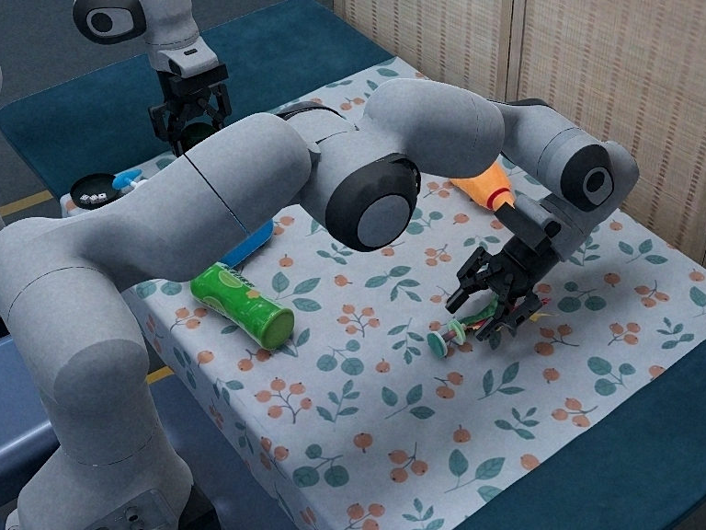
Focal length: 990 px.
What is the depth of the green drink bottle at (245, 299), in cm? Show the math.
Actual span ≈ 6.0 cm
Opposite edges: (231, 320), (256, 286)
Span in the image = √((256 − 231)² + (320 − 286)²) = 42 px
Distance = focal length × actual span ÷ span in the image = 990 × 6.0 ÷ 42 = 141.4 cm
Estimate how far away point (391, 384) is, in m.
1.401
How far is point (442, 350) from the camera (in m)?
1.415
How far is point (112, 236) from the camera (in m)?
1.001
